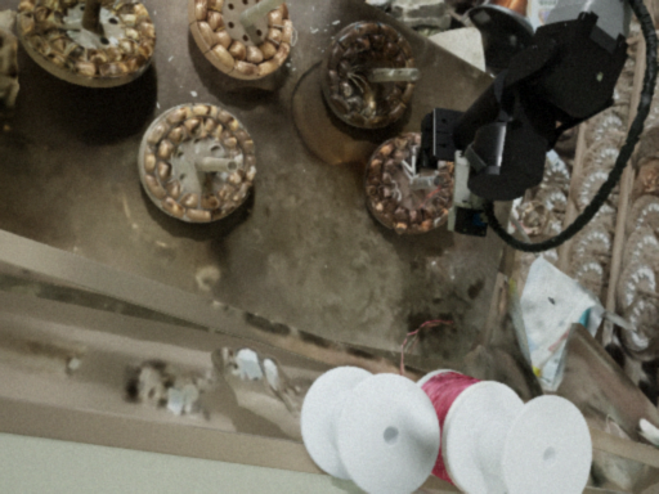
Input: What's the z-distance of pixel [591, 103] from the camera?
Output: 62.3 cm
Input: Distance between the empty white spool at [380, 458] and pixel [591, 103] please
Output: 43.3 cm
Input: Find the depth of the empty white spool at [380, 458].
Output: 75.5 cm
